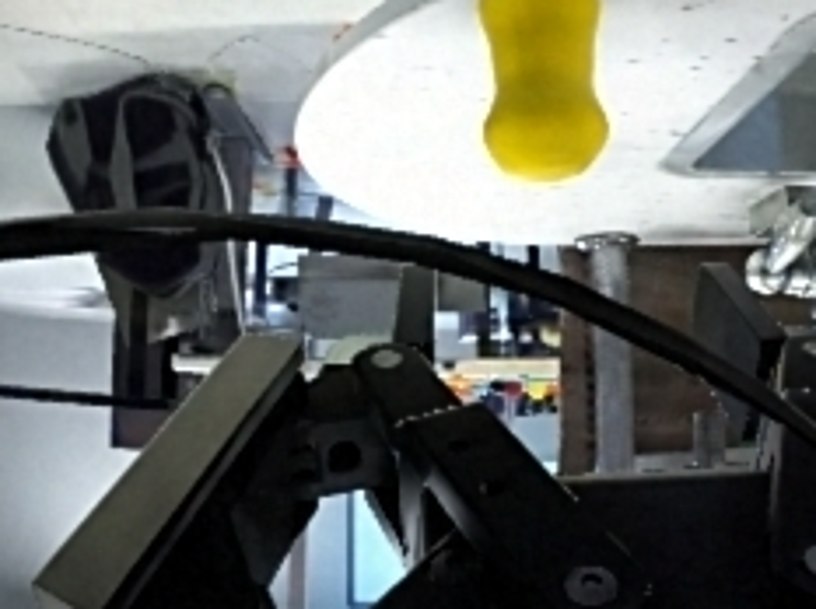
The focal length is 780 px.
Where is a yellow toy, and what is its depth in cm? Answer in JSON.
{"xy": [534, 99], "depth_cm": 18.0}
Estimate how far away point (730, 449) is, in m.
0.487
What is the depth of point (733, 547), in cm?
8.0
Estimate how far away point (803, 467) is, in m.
0.084
